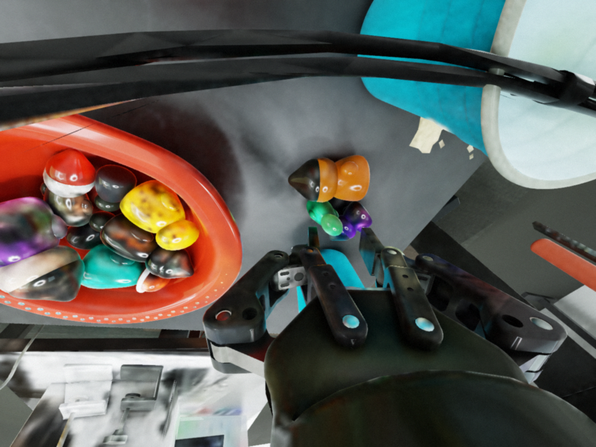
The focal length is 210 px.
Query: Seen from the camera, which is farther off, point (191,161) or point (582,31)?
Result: point (191,161)
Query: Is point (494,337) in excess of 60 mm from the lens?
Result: yes
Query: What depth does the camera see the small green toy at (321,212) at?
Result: 178 mm
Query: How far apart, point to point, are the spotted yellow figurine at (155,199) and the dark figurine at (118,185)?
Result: 24 mm
